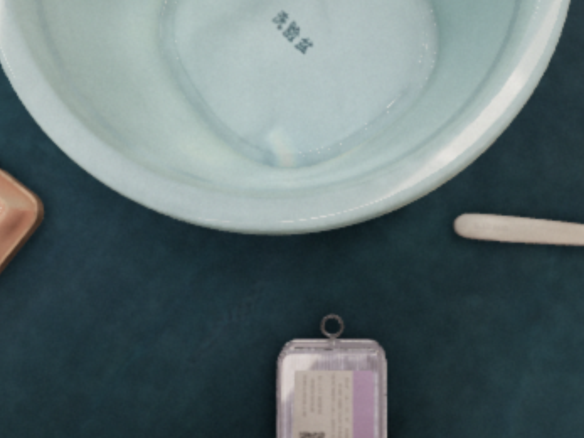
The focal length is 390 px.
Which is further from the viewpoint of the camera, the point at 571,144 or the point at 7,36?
the point at 571,144

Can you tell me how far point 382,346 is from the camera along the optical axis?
225mm

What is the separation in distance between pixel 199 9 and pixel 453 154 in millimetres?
192

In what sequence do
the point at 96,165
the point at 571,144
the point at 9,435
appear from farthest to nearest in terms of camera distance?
the point at 9,435 > the point at 571,144 > the point at 96,165

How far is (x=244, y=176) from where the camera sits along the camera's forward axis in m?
0.205

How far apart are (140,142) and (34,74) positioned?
4.7cm

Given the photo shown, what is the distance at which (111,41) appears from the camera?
8.81 inches

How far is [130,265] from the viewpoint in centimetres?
25.0

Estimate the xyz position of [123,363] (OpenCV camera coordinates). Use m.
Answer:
(-0.097, 0.085, 0.246)

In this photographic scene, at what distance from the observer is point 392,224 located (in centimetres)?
23.0

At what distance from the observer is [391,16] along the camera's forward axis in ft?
0.773

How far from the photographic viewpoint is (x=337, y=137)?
0.234m

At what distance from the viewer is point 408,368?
22.1 cm

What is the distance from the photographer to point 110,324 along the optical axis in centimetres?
24.9

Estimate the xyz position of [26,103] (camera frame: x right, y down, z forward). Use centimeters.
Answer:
(-10.8, -4.8, 17.7)

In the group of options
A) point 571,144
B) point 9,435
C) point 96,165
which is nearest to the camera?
point 96,165

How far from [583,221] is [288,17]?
0.726ft

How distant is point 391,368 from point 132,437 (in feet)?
0.514

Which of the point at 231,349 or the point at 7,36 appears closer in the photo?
the point at 7,36

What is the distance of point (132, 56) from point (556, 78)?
0.255 metres

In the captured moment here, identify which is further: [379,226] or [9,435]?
[9,435]

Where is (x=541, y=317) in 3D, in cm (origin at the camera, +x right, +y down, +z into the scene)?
(14.9, 5.9, 21.3)

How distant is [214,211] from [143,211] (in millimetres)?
108
